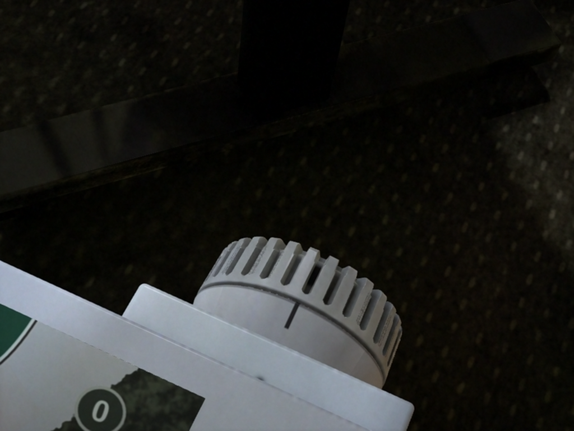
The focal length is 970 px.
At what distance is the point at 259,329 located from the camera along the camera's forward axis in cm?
25.7

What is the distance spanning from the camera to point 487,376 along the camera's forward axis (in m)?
0.885

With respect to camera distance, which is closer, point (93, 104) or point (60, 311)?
point (60, 311)

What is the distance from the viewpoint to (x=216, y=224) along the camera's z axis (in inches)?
37.07

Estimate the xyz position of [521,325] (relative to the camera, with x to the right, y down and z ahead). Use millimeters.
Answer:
(220, 103, 914)

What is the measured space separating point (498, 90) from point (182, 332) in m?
0.869

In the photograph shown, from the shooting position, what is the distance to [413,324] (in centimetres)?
90.5

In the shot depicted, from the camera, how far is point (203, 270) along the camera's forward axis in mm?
915

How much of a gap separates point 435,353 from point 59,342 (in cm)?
69.1

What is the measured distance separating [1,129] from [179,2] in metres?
0.249

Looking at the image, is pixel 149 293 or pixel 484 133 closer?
pixel 149 293

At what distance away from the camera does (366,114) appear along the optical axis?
1.026 meters

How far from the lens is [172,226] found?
936 millimetres

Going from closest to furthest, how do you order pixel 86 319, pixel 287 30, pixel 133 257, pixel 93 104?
pixel 86 319 → pixel 287 30 → pixel 133 257 → pixel 93 104

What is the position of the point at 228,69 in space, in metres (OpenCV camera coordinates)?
(-0.063, -0.156, 1.041)

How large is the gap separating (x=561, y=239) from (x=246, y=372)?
0.779 metres

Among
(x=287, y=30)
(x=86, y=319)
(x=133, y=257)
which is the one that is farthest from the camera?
(x=133, y=257)

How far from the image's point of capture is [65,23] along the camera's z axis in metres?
1.054

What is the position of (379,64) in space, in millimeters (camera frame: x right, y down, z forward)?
(93, -152, 981)

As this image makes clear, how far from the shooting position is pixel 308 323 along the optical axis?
257 mm

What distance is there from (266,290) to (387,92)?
0.725 metres

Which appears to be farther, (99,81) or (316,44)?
(99,81)

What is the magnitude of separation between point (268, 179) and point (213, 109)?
3.69 inches
